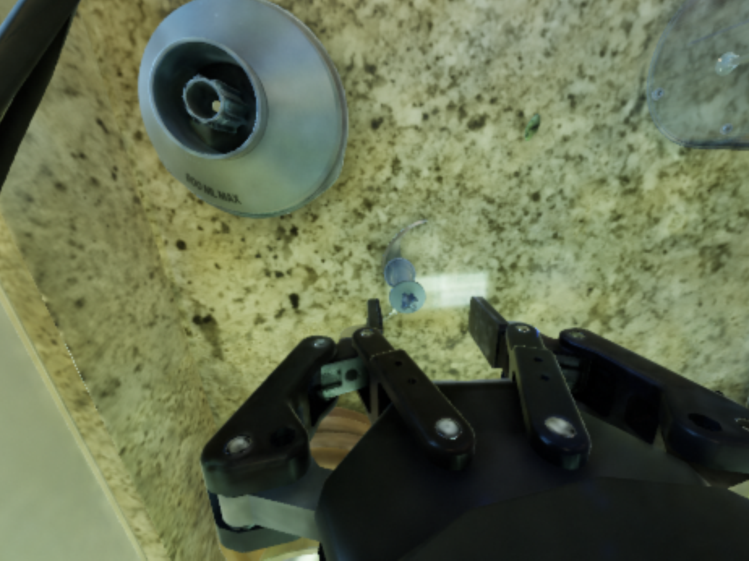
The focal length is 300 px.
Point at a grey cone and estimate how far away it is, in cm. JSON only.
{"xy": [239, 141], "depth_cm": 18.3}
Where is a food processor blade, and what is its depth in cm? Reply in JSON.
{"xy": [401, 286], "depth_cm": 21.9}
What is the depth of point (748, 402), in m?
0.34
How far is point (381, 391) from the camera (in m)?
0.10
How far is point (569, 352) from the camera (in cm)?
11.4
